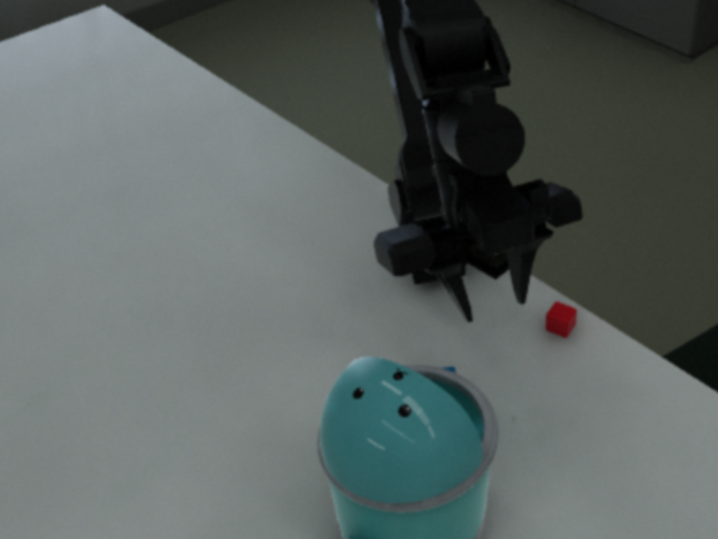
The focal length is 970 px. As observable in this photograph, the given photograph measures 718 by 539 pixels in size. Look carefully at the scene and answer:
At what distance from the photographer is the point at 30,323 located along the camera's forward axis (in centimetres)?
111.7

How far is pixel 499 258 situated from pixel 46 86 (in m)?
0.763

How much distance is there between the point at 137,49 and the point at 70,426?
29.28 inches

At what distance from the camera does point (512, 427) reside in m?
0.937

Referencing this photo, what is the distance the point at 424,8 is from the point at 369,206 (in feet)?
1.410

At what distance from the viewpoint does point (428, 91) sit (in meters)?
0.791

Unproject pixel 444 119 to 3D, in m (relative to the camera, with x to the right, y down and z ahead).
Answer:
(0.071, -0.122, 0.788)

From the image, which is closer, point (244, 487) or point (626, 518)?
point (626, 518)

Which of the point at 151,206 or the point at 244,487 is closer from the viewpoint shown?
the point at 244,487

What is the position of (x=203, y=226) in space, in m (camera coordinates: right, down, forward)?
(-0.181, -0.052, 1.218)

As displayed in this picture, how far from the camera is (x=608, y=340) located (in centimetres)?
101.0

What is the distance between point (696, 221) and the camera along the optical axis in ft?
7.440

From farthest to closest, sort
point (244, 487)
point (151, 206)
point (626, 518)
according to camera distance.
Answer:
1. point (151, 206)
2. point (244, 487)
3. point (626, 518)

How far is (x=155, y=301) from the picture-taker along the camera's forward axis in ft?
3.692

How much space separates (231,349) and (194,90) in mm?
538

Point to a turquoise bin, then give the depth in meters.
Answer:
(408, 500), 0.739 meters

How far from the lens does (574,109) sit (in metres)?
2.676

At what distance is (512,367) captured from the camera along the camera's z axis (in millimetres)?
995
